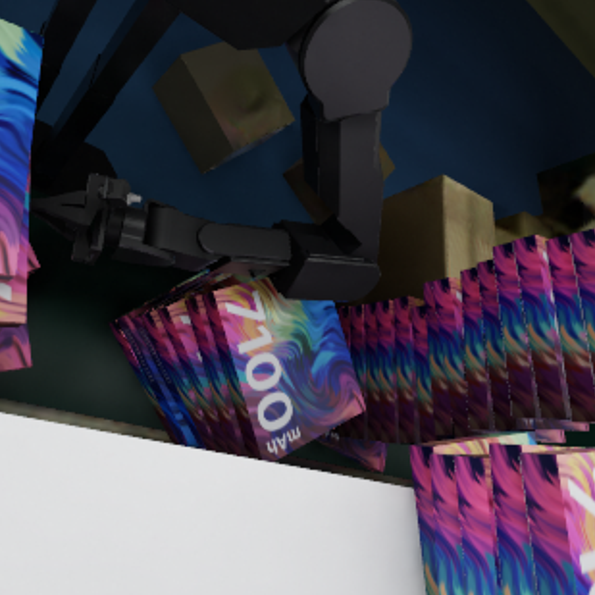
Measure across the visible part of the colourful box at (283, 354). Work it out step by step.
Real size ~ 28.5 cm
Opposite edges: (261, 279), (309, 442)
Apparent size = sqrt((309 - 261)**2 + (442 - 279)**2) = 170 px
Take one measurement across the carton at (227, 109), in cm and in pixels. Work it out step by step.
Real size ~ 44.6 cm
Opposite edges: (193, 50), (250, 149)
Apparent size = sqrt((250 - 193)**2 + (149 - 50)**2) = 114 px
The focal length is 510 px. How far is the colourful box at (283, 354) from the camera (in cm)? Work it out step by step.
Distance from the camera = focal length * real size / apparent size = 510 * 28.5 / 170 = 85.5 cm
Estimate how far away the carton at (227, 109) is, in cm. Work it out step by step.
Distance from the camera = focal length * real size / apparent size = 510 * 44.6 / 114 = 199.5 cm
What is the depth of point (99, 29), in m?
1.977
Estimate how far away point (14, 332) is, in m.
0.670
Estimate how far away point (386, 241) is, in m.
1.564
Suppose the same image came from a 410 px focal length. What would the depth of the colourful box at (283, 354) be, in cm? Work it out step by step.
Distance from the camera = focal length * real size / apparent size = 410 * 28.5 / 170 = 68.7 cm
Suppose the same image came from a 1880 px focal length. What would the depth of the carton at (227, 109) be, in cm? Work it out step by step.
Distance from the camera = focal length * real size / apparent size = 1880 * 44.6 / 114 = 735.5 cm
